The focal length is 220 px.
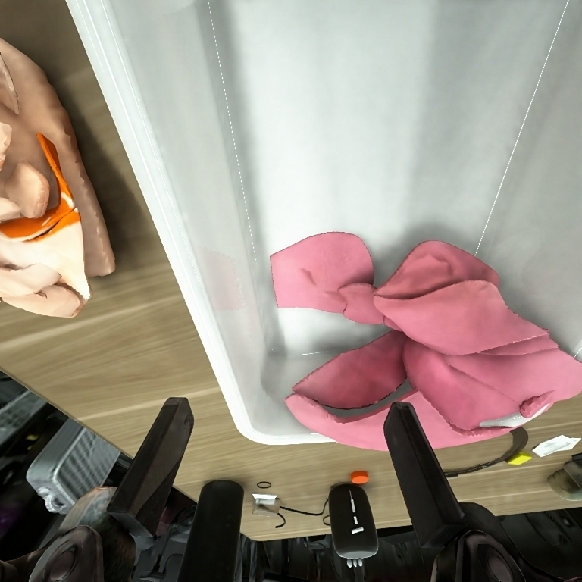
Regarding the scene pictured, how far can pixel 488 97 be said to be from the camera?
0.15 metres

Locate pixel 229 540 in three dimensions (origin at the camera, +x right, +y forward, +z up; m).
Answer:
(-0.116, 0.408, -0.467)

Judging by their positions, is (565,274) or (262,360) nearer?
(565,274)

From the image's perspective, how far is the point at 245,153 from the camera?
0.556 feet

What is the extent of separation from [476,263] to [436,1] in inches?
6.83

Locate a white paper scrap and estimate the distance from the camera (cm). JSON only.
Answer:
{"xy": [557, 442], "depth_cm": 41.2}

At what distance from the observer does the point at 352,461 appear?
1.464 feet

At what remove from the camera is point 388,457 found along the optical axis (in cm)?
43.8

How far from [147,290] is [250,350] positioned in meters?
0.13

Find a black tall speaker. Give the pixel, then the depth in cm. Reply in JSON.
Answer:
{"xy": [222, 511], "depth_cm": 43.3}

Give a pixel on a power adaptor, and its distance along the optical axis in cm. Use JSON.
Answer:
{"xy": [270, 504], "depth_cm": 52.7}

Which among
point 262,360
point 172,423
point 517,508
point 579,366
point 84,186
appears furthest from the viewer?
point 517,508

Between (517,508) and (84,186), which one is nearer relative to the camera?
(84,186)

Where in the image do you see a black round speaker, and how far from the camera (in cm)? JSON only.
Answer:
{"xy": [352, 523], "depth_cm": 43.5}

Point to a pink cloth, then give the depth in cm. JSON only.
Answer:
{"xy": [442, 326], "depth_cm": 17.7}

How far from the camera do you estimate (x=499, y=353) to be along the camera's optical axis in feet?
0.56

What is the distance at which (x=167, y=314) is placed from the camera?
25.0 cm

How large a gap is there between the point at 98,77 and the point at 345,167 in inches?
5.92

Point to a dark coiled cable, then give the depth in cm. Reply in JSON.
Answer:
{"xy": [520, 437], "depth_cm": 40.0}

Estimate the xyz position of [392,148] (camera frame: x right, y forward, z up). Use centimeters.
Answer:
(7.9, 16.9, 11.0)

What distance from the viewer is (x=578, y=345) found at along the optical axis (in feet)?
0.49

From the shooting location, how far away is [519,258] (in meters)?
0.18

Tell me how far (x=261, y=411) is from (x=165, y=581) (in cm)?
186.5
